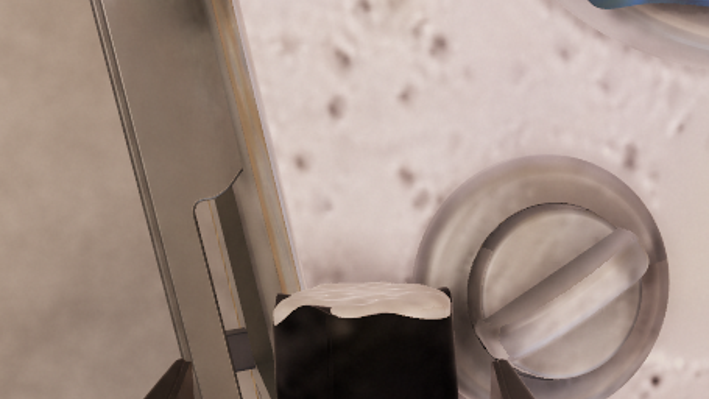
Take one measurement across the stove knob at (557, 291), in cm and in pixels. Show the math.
Actual size ≈ 3.5 cm
Opposite edges: (478, 252), (632, 329)
Size in pixels = √((632 − 478)² + (329 − 252)²) = 172 px
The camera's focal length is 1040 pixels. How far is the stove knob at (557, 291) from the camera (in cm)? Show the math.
Depth = focal length × actual size ÷ size in pixels = 1040 × 3.5 ÷ 172 = 21.2 cm
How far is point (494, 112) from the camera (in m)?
0.208
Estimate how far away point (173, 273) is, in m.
0.327
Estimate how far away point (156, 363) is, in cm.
80.2
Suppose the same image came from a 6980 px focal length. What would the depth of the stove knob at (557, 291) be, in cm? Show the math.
Depth = focal length × actual size ÷ size in pixels = 6980 × 3.5 ÷ 172 = 142.0 cm
